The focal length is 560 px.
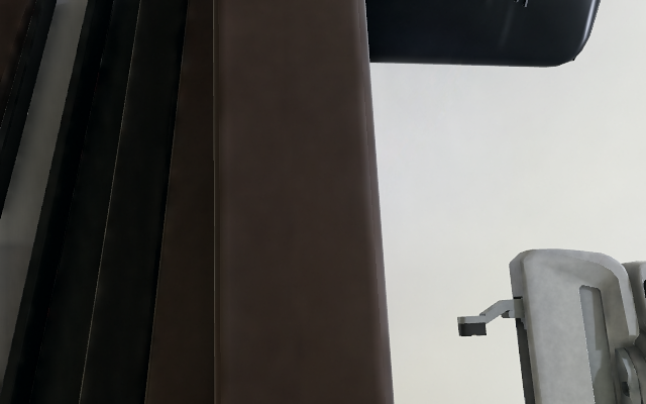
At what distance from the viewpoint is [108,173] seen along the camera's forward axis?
0.163m

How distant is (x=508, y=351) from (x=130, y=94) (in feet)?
5.647

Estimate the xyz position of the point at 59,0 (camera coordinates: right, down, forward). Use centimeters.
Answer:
(-9.3, -7.1, 19.6)

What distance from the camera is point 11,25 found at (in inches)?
7.08

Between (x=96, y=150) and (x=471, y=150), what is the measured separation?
1399 mm

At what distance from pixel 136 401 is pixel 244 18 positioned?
9.0 cm

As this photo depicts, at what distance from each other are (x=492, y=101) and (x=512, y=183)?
0.770 ft

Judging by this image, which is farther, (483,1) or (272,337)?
(483,1)

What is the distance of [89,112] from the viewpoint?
0.581 ft

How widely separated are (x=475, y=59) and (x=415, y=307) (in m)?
1.350

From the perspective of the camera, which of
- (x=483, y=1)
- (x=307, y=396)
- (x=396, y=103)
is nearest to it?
(x=307, y=396)

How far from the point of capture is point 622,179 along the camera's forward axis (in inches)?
59.36

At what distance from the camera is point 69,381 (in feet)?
0.442

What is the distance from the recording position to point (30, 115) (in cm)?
17.3

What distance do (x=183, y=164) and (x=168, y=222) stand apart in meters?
0.018

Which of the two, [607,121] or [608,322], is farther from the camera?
[607,121]

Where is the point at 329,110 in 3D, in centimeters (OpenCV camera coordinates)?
(0.1, -1.3, 7.7)

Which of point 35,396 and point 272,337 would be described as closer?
point 272,337

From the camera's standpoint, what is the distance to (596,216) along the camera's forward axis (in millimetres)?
1545

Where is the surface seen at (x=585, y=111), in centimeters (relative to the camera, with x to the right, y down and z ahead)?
(68.2, -23.4, 144.6)

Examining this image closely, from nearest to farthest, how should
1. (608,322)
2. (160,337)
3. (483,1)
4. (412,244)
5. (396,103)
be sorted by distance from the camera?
(160,337), (483,1), (608,322), (396,103), (412,244)

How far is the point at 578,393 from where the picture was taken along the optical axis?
0.393 meters

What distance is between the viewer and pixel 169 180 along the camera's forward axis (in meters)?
0.151
